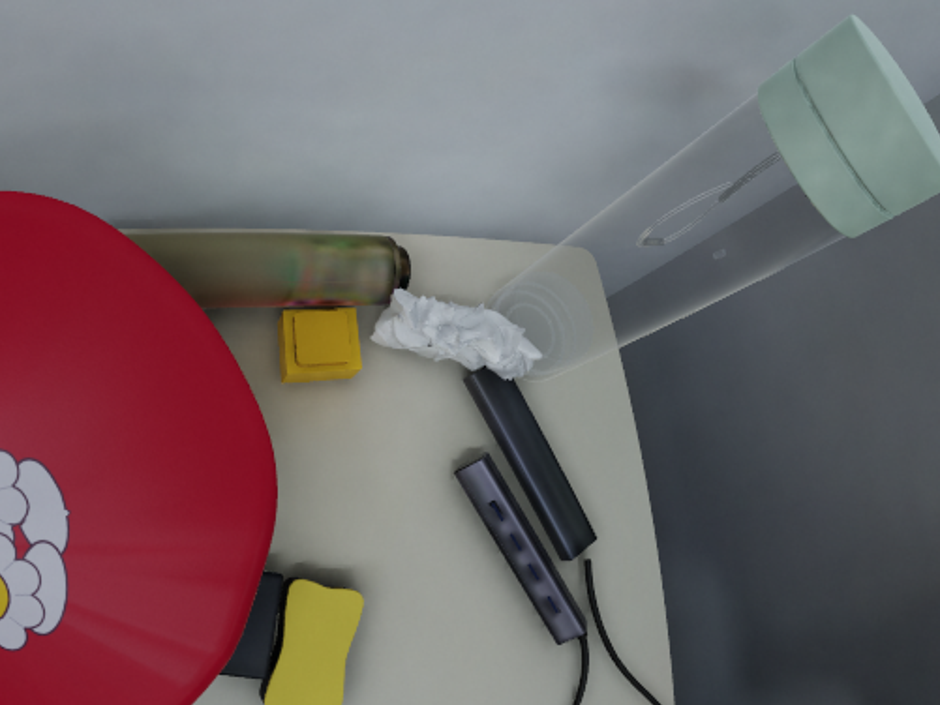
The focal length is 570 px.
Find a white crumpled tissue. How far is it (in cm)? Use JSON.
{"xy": [423, 334], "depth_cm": 29.4}
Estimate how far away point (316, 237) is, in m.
0.28
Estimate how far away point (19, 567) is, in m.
0.14
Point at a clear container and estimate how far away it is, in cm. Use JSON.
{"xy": [727, 224], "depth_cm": 18.1}
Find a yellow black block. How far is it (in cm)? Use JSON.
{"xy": [314, 623], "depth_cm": 23.6}
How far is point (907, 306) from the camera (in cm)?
27.2
